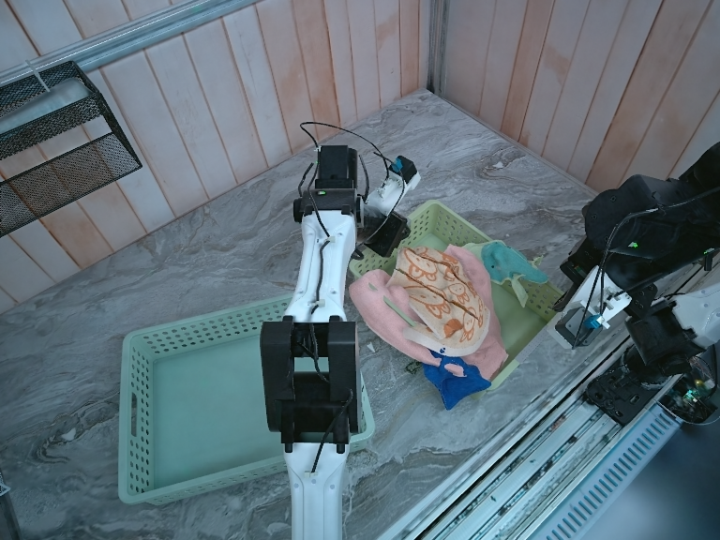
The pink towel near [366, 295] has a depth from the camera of 77.2 centimeters.
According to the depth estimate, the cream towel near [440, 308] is 74.1 centimeters from the camera.
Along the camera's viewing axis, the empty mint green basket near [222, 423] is 77.6 centimeters out.
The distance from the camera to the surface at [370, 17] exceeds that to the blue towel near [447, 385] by 31.7 centimeters.
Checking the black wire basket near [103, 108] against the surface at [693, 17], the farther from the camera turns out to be the surface at [693, 17].
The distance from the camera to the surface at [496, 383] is 70.2 centimeters.
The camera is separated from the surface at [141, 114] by 87.5 centimeters.
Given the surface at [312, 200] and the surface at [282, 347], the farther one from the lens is the surface at [312, 200].
